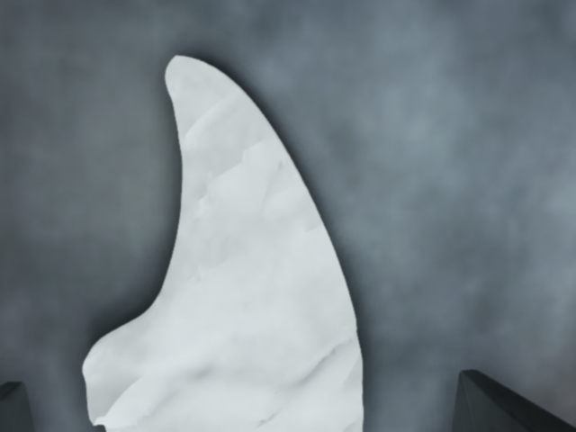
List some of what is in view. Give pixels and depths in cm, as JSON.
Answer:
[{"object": "crumpled white tissue", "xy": [213, 343], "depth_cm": 10.7}]

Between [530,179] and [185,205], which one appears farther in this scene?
[530,179]

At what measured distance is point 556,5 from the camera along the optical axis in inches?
4.48

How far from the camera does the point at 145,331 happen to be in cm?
10.9

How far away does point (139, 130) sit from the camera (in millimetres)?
114

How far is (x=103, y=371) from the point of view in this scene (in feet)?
0.387

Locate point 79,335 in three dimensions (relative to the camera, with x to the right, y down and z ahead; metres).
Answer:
(-0.038, 0.022, 0.121)

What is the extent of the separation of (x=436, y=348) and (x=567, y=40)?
61 millimetres

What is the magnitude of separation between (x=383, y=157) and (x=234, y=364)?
45 millimetres

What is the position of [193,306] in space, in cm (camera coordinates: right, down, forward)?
(-1.4, 1.4, 9.9)

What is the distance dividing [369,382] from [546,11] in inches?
2.95

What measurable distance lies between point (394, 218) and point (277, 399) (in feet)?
0.126

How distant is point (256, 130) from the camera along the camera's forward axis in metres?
0.097

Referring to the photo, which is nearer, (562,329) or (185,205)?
(185,205)

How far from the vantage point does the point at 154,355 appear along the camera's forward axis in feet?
0.360

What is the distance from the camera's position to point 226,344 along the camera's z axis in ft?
0.354

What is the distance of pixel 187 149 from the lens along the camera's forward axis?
0.103 m
